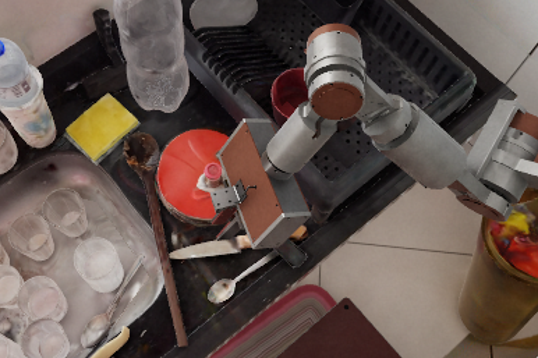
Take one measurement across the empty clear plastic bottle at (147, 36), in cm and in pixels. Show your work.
Actual size ≈ 10.0 cm
Endpoints: (120, 42), (183, 29)
Size in the image = √((183 − 120)² + (42 − 29)²) = 64 px
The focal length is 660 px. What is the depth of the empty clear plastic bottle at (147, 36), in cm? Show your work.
Depth = focal length × actual size / size in the image = 660 × 10.0 / 64 = 103.1 cm
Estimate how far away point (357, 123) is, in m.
1.179
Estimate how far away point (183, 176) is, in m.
1.115
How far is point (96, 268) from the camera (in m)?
1.144
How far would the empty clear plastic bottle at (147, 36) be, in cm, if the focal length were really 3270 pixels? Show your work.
Depth = focal length × actual size / size in the image = 3270 × 10.0 / 64 = 510.9 cm
